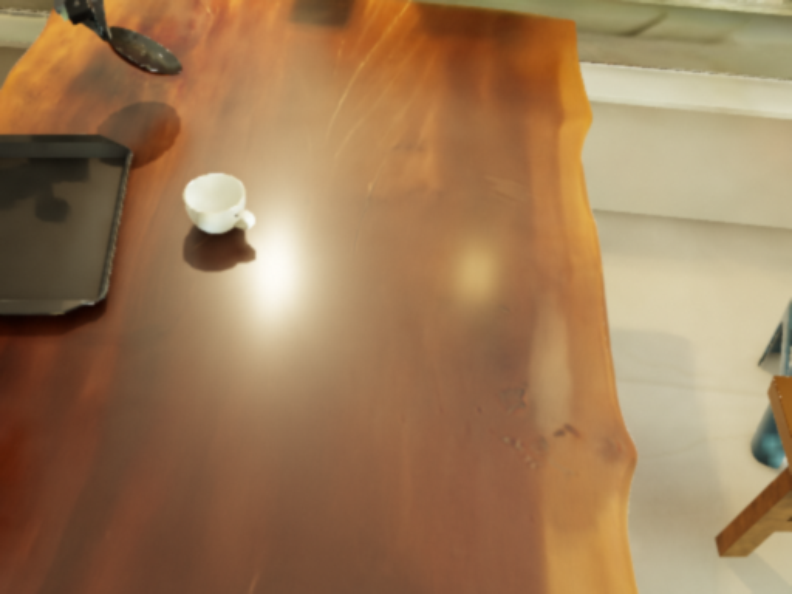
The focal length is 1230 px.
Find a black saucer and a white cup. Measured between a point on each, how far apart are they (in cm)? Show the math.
Black saucer: at (153, 59), depth ≈ 225.8 cm
White cup: at (215, 191), depth ≈ 208.7 cm
Difference across the image ≈ 29.2 cm
Depth difference = 225.8 − 208.7 = 17.1 cm
Distance = √(difference across the image² + depth difference²) = √(29.2² + 17.1²) = 33.8 cm
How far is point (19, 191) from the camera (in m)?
2.12
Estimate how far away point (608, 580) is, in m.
1.63
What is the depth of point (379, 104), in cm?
233.0
